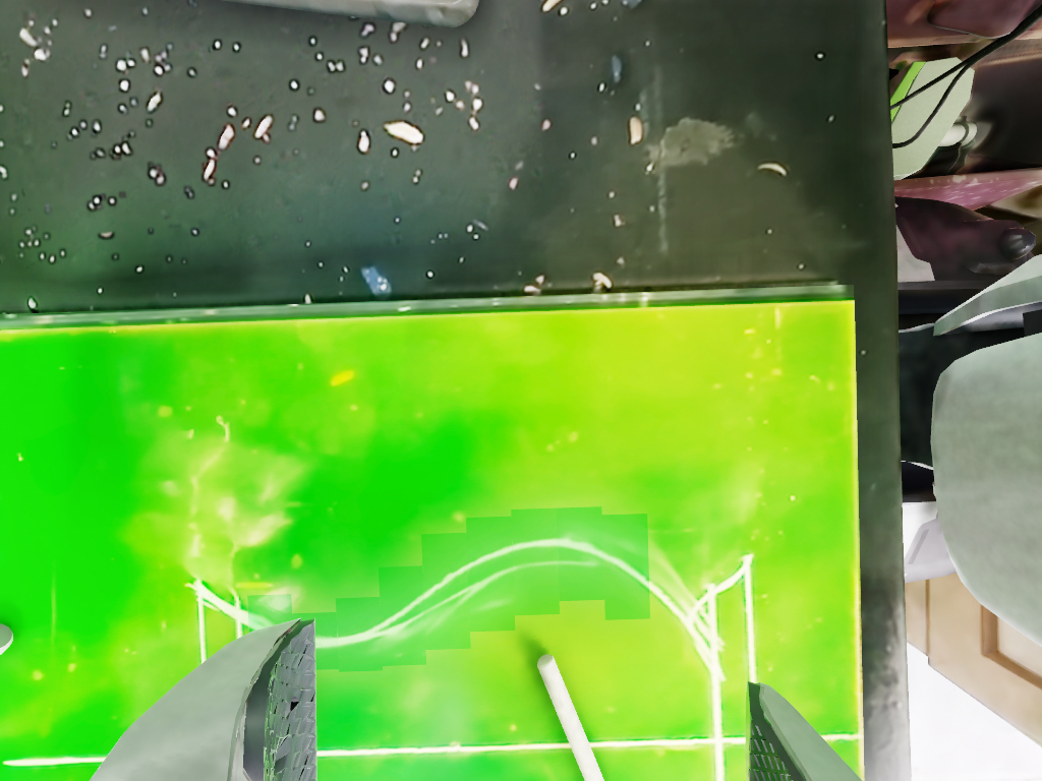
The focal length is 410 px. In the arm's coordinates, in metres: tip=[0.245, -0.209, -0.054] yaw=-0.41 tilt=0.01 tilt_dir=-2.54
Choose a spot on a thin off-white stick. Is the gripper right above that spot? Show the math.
Thin off-white stick: at (575, 736)
Where the gripper would land: (527, 604)
Error right in the picture ≈ 0.016 m
Error up in the picture ≈ -0.041 m
Picture right, in the arm's axes = (cos(yaw), sin(yaw)) = (cos(-0.41), sin(-0.41)) = (0.917, -0.399)
Picture up, in the arm's axes = (-sin(yaw), cos(yaw)) = (0.399, 0.917)
Move = error right * picture right + error up * picture up = 0.016 * (0.917, -0.399) + (-0.041) * (0.399, 0.917) = (-0.002, -0.044) m
New position = tip + move = (0.245, -0.209) + (-0.002, -0.044) = (0.243, -0.253) m
Length of the move = sqrt((-0.002)^2 + (-0.044)^2) = 0.044 m
Lined up (within 0.02 m)? 0.044 >= 0.02, so no
